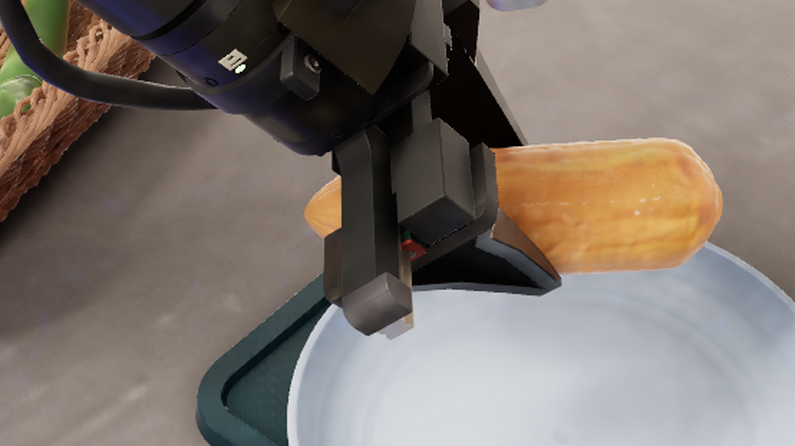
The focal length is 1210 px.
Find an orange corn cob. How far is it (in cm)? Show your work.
Position in the image: (633, 218)
Edge pixels: (604, 140), (612, 272)
Size in pixels = sqrt((612 - 604)**2 + (272 - 140)**2) = 132 px
Real size ~ 4.4 cm
Distance from the camera = focal length * real size / size in pixels = 1210 * 4.4 / 132 = 40.3 cm
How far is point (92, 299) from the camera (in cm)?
52.0
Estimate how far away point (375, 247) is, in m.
0.313
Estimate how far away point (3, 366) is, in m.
0.494
